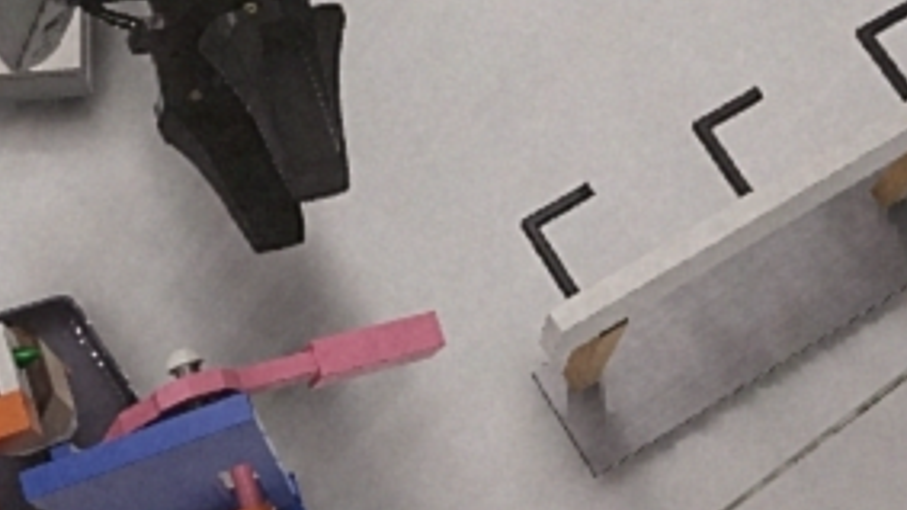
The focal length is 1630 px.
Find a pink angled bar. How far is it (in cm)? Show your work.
Location: (399, 348)
Edge pixels: (119, 416), (442, 330)
Span in pixels = sqrt((442 - 119)**2 + (416 - 330)**2) = 334 px
Physical span ~ 12.3 cm
Depth = focal length * physical span / span in pixels = 1630 * 12.3 / 334 = 60.0 cm
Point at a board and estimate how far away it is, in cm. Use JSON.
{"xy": [825, 258], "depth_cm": 81.1}
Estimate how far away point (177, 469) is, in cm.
59.3
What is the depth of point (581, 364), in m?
0.735
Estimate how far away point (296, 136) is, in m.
0.611
